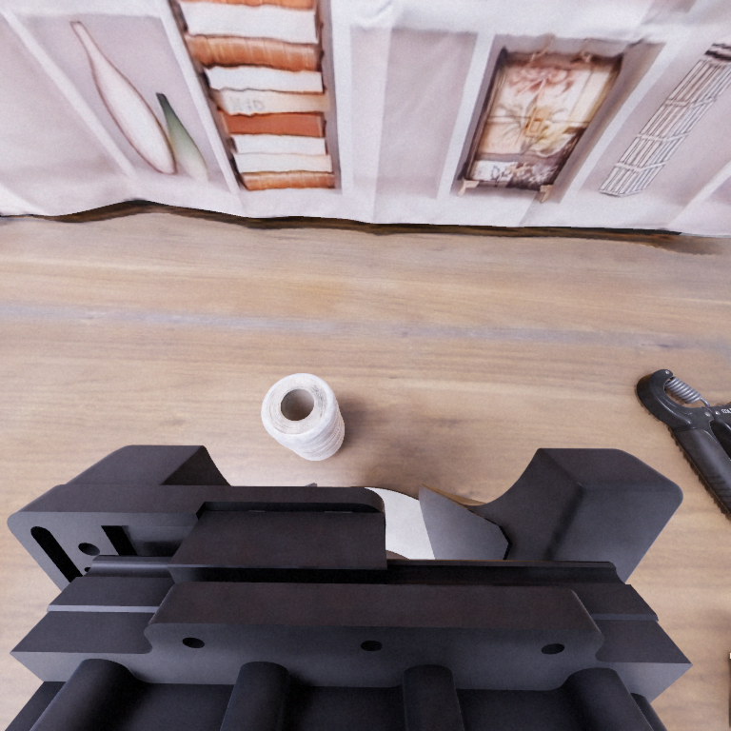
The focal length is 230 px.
### Which of point 481,136 and the white thread spool near 309,403 is at the front, depth-wise?
the white thread spool near 309,403

### I'm wondering how far the white thread spool near 309,403 is from the black grip strengthener near 708,450.
about 0.380 m

### Estimate the real-world distance between point 723,426 and point 697,58.
about 0.387 m

### Range to the black grip strengthener near 708,450?
about 0.218 m

